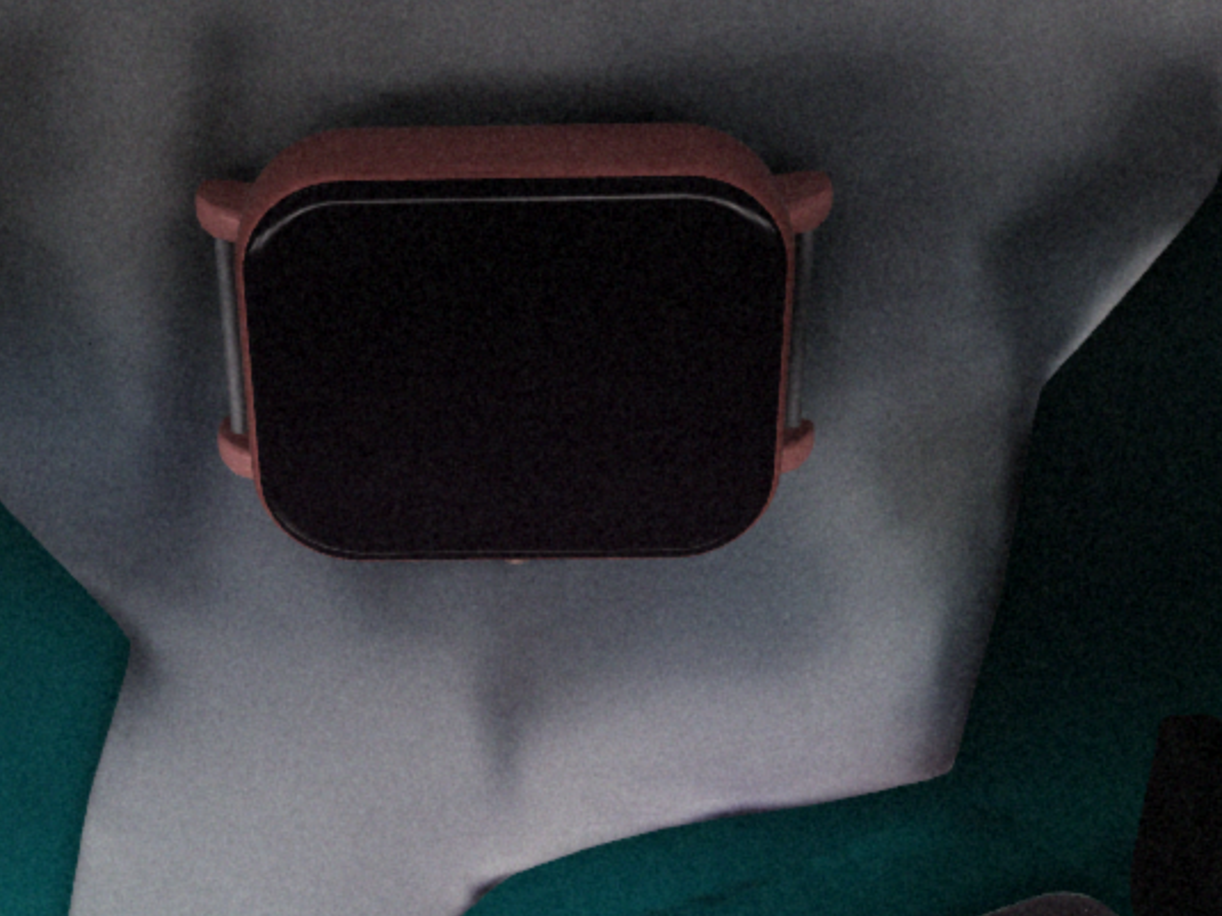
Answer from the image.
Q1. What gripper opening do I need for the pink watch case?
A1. About 0.051 m

